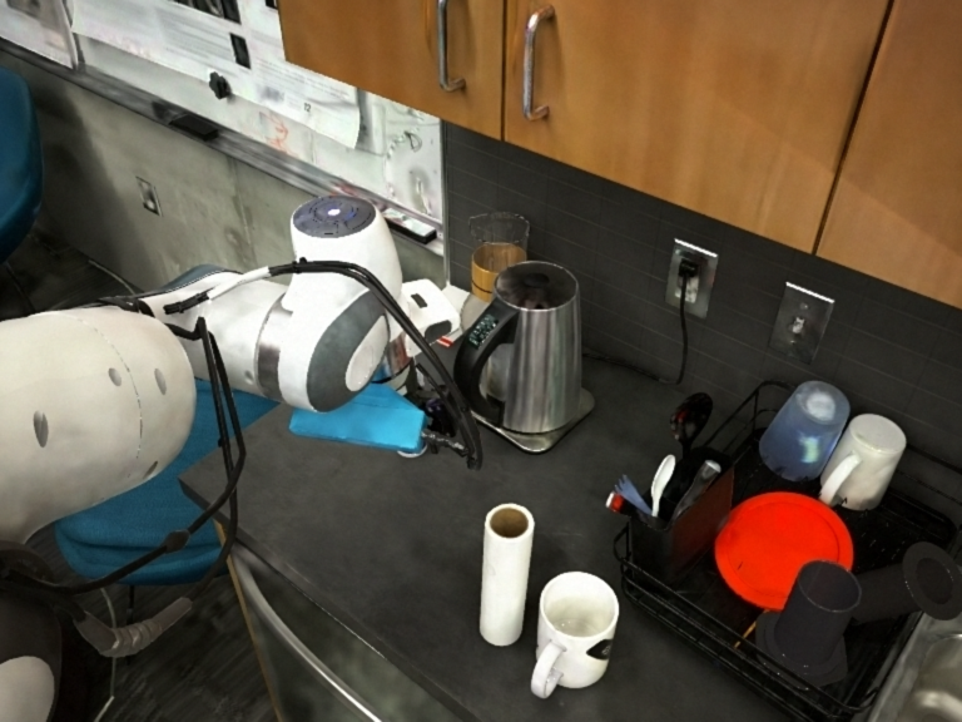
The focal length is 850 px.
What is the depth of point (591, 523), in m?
1.160
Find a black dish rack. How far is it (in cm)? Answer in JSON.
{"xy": [797, 677], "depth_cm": 86.1}
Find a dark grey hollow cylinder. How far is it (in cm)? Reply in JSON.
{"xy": [818, 647], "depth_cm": 90.1}
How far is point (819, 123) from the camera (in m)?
0.685
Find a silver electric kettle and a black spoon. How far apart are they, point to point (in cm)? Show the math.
Silver electric kettle: at (545, 319), depth ≈ 113.9 cm
Black spoon: at (700, 402), depth ≈ 100.6 cm
Difference across the image ≈ 20.2 cm
Depth difference = 113.9 − 100.6 = 13.3 cm
Straight-line distance = √(difference across the image² + depth difference²) = √(20.2² + 13.3²) = 24.2 cm
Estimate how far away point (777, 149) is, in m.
0.719
